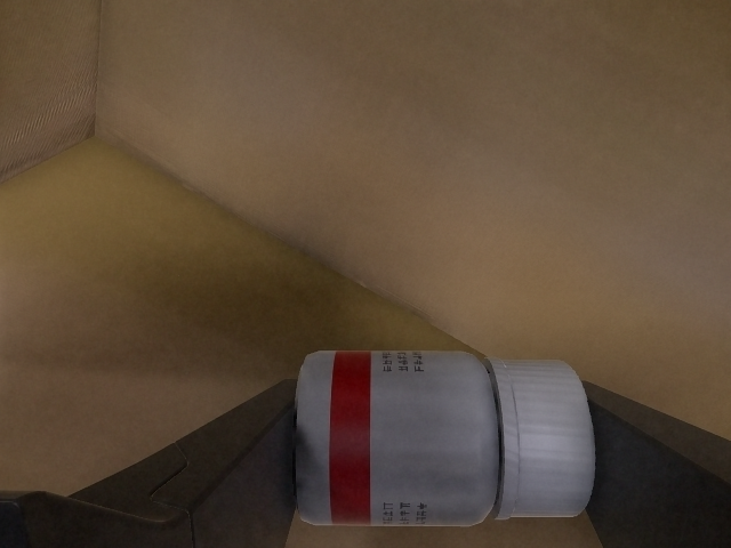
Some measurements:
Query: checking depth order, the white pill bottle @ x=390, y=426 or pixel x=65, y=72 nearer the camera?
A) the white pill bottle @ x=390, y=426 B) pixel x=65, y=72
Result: A
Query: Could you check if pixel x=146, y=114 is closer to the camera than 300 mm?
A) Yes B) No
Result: A
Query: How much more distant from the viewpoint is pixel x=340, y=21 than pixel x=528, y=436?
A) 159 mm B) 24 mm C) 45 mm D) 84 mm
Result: C
